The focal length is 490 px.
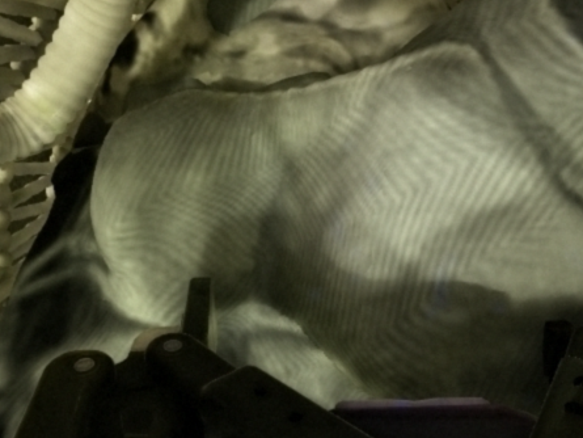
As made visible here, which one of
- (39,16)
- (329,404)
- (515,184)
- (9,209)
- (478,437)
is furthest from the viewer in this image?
(9,209)

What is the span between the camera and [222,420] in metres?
0.09

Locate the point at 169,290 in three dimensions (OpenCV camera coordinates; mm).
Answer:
(-41, 24, 160)

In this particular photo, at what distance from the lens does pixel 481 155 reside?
0.12 meters

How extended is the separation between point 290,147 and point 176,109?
5.6 cm

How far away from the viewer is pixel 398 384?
0.401 ft

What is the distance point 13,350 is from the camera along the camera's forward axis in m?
0.17

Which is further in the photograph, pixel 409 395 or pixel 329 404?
pixel 329 404

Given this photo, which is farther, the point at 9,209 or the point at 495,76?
the point at 9,209

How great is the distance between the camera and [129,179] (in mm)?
165

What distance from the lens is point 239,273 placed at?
0.17m

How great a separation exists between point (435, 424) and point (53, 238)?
0.18m

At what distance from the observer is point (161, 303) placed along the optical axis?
0.16 metres

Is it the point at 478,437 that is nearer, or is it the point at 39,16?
the point at 478,437

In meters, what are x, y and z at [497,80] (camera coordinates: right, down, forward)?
(0.049, -0.033, 0.122)

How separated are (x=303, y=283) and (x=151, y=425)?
0.207ft

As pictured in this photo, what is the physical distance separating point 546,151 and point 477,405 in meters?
0.06

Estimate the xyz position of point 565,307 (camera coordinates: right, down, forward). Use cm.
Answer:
(7.0, 2.3, 12.7)

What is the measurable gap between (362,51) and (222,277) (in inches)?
6.25

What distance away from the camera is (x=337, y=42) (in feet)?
0.85

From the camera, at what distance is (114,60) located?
257mm

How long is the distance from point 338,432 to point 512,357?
0.229 ft

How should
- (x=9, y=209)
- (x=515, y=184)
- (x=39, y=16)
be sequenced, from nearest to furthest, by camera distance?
(x=515, y=184)
(x=39, y=16)
(x=9, y=209)
